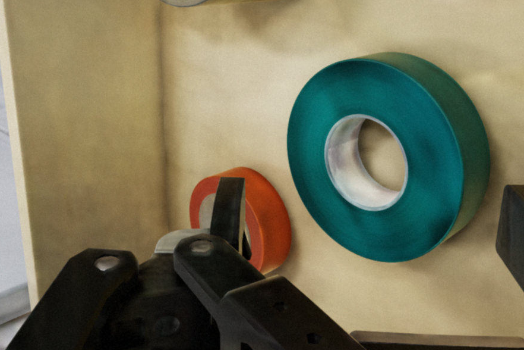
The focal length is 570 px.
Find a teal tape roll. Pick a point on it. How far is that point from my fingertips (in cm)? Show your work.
Where the fingertips would meet: pixel (370, 200), depth ≈ 17.1 cm
Teal tape roll: pixel (434, 145), depth ≈ 17.8 cm
Forward = object depth - fingertip depth = 17.8 - 17.1 = 0.7 cm
Right of the fingertips ≈ 2.2 cm
Down from the fingertips ≈ -1.6 cm
Distance = √(forward² + right² + down²) = √(0.7² + 2.2² + (-1.6)²) = 2.8 cm
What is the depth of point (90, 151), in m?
0.291
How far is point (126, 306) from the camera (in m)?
0.110
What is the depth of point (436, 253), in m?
0.210
